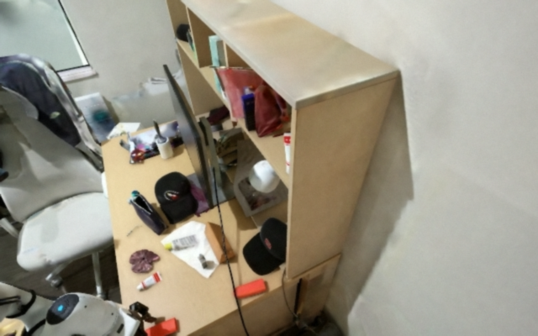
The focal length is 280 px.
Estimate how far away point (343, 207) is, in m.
0.873
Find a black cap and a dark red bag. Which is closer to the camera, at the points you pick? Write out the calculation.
Black cap: at (261, 254), depth ≈ 110.9 cm
Dark red bag: at (271, 122), depth ≈ 84.7 cm
Comparison: 84.7 < 110.9
Closer: dark red bag
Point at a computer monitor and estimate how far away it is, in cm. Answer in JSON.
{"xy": [198, 141], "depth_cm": 84.6}
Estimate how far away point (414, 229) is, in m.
0.701
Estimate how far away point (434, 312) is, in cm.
74.2
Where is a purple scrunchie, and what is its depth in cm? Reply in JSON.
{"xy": [139, 265], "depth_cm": 107.8}
